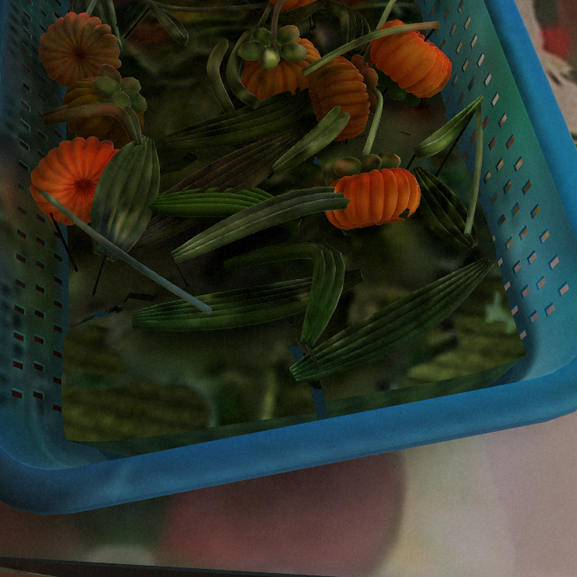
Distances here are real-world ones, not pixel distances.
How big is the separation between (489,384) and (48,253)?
17.4 cm

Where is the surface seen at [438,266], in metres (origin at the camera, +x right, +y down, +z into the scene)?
(0.055, -0.008, 0.263)

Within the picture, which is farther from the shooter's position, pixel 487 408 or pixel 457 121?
pixel 457 121

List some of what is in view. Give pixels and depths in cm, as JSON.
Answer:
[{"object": "leaf", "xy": [382, 329], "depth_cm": 24.5}]

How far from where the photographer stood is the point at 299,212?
24.6cm

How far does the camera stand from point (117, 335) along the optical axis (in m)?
0.262

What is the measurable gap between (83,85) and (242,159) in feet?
0.229

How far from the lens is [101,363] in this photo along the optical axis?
0.845ft

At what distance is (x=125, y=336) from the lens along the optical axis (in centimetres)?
26.2

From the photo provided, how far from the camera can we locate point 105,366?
257 millimetres

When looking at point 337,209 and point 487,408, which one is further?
point 337,209

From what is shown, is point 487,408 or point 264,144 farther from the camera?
point 264,144

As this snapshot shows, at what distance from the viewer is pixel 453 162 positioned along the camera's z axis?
281mm

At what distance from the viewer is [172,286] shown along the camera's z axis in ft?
0.723

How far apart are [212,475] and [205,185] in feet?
0.351

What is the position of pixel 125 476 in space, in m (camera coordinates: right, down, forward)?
(-0.046, 0.054, 0.211)

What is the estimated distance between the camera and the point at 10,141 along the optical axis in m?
0.278

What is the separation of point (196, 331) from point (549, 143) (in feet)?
0.452
